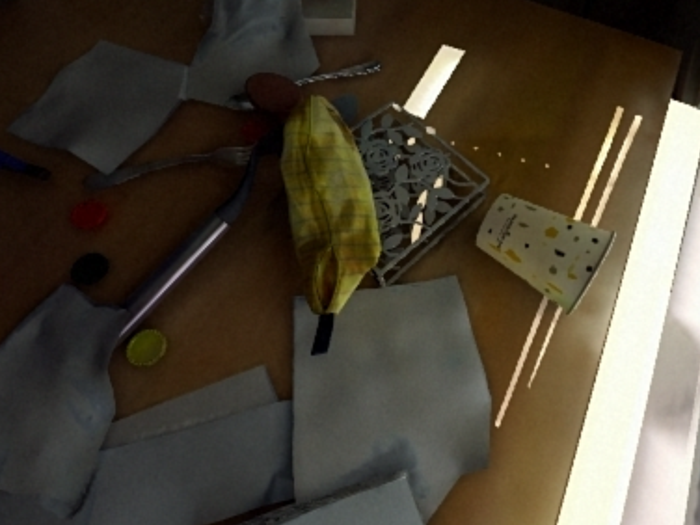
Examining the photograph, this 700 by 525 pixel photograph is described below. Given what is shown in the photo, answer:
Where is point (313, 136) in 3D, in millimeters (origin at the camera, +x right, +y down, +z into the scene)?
(-29, -116, 383)

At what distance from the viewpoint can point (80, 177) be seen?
518 millimetres

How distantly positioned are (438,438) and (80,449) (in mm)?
293

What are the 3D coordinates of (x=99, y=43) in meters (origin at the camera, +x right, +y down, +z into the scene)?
(-0.321, -0.292, 0.589)

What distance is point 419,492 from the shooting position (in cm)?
35.3

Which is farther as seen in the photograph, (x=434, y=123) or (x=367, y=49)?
(x=367, y=49)

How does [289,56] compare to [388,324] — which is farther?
[289,56]

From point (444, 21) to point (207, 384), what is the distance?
538 mm

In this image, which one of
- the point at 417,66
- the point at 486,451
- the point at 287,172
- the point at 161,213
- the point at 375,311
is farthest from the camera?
the point at 417,66

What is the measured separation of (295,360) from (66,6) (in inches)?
24.14

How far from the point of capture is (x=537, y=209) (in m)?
0.362

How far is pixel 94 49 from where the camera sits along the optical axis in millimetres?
587

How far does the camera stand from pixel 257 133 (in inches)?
19.99

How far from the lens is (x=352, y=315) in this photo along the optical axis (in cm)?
41.2

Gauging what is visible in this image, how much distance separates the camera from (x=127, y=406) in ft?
1.378

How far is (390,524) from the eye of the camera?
1.095ft

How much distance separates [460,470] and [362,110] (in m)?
0.401
